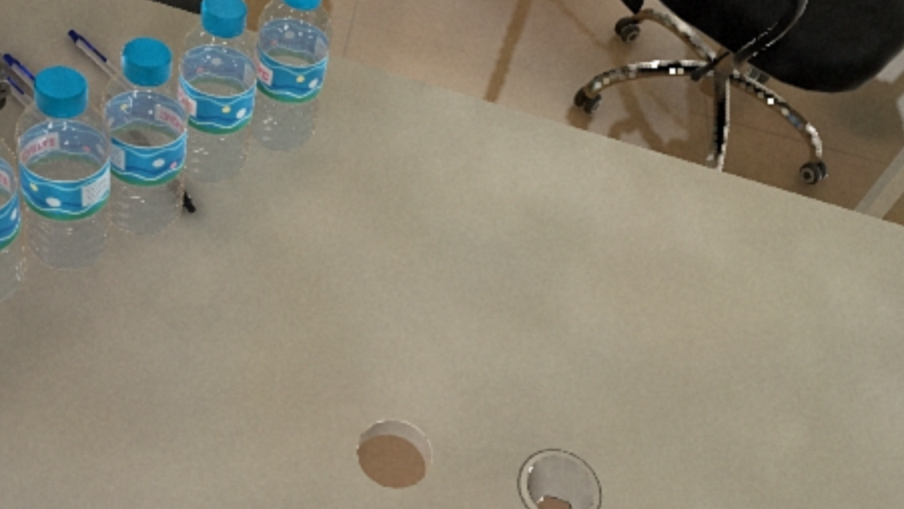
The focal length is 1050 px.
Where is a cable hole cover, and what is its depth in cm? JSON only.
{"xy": [568, 475], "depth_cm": 77.7}
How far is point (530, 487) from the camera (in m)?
0.762
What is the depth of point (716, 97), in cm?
215.9
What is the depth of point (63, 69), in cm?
66.5
